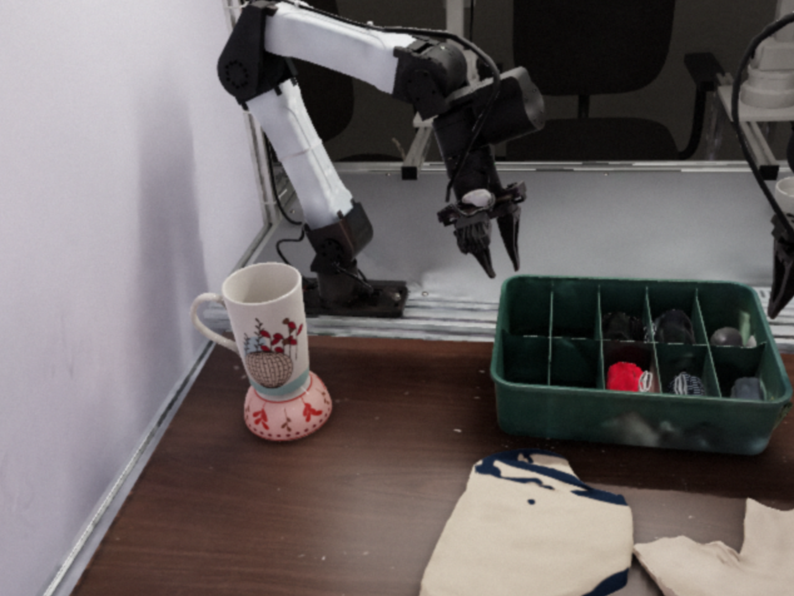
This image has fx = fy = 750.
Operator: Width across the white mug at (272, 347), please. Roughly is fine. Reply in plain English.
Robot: The white mug at (272, 347) has a width of 12 centimeters.
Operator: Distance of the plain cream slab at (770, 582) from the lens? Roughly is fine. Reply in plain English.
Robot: The z-distance from the camera to the plain cream slab at (770, 582) is 68 centimeters.
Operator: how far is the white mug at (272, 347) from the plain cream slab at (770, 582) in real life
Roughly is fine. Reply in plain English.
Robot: The direct distance between the plain cream slab at (770, 582) and the white mug at (272, 347) works out to 54 centimeters.
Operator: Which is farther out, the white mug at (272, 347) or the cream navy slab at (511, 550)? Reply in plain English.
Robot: Measured from the camera, the farther of the white mug at (272, 347) and the cream navy slab at (511, 550) is the white mug.
